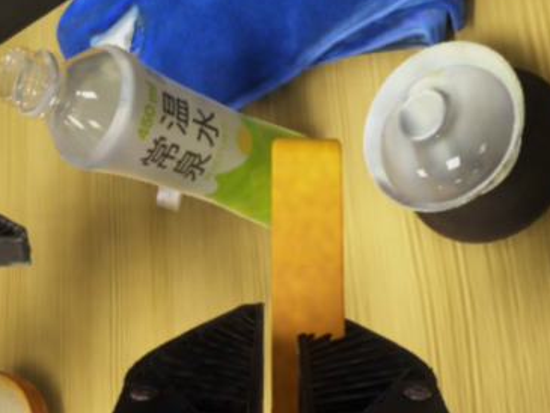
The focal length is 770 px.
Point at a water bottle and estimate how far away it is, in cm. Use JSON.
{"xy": [86, 119], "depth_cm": 36.2}
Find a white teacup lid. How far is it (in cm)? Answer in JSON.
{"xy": [439, 112], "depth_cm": 37.2}
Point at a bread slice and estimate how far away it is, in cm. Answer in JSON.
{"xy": [312, 181], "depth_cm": 16.7}
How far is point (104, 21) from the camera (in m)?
0.612
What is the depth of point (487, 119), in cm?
36.7
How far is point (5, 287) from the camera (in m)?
0.707
